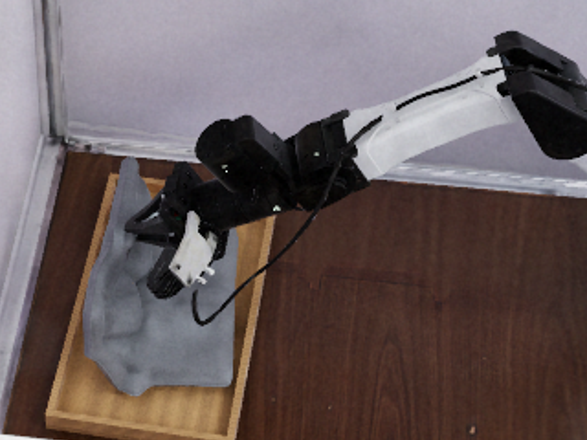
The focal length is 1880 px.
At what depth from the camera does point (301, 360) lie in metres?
2.178

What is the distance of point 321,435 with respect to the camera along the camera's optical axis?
211.1cm

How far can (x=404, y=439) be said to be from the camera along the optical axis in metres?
2.114

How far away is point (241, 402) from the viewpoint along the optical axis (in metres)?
2.118

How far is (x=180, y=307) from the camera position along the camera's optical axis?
2.180 metres

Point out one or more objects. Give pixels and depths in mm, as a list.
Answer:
- wooden tray (121, 428): 2075 mm

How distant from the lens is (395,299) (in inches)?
88.33

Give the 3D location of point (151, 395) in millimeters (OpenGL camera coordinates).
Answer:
(-160, -197, -2124)

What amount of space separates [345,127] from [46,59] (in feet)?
1.662

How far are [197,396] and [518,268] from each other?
43.3 cm

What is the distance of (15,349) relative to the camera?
2180mm

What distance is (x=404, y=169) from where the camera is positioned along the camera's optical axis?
8.026 feet

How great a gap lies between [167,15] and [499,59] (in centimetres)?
50.6

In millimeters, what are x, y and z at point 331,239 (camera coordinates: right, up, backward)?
(45, -23, -2301)
